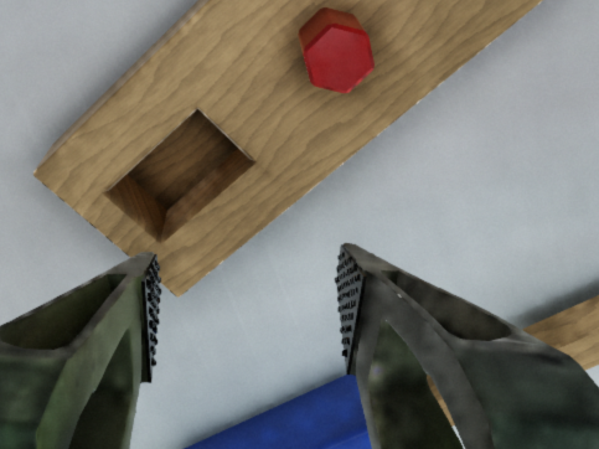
From where this photo was taken, how far away is the pin at 336,68, in inches? Roughly is fine. Leave out the unit. Answer: 7
Guess how far the point at 166,403 is from the lens. Give it in inches. Roughly is fine. Leave out the unit. Answer: 11
The point at 227,320 is how far from the camera, in inches? Roughly is fine. Leave out the unit. Answer: 11
If you measured from the camera, would the point at 396,113 or the point at 237,423 be closer? Answer: point at 396,113
Say the depth of the point at 270,21. Give it in inches. Roughly is fine. Leave out the unit. Answer: 7
Let me know the depth of the point at 110,56. Give it in inches. Roughly is fine. Leave out the unit. Answer: 8
How far is the point at 161,273 from where the picture was taken, in inches? Roughly is fine. Leave out the unit. Answer: 9
